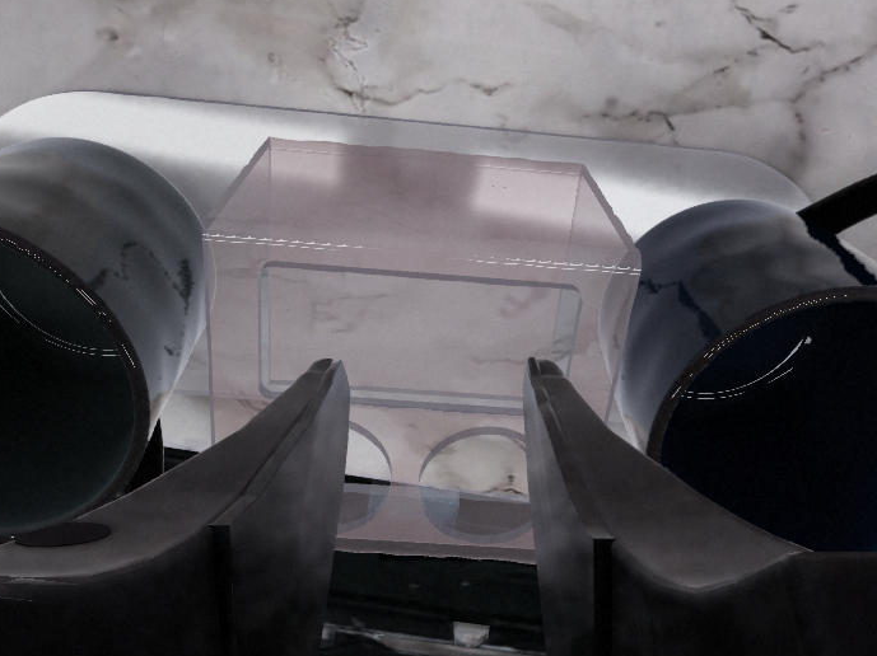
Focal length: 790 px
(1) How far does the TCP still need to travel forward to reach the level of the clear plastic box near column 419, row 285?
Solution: Roughly 8.7 cm ahead of the tips.
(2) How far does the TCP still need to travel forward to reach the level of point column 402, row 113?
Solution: Roughly 12.2 cm ahead of the tips.
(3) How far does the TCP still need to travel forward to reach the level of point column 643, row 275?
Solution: Roughly 7.2 cm ahead of the tips.
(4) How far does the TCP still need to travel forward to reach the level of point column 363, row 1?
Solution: Roughly 13.7 cm ahead of the tips.
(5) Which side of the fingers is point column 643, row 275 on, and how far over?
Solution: 6.0 cm to the right.
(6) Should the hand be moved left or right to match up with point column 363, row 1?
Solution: Left, no doubt.
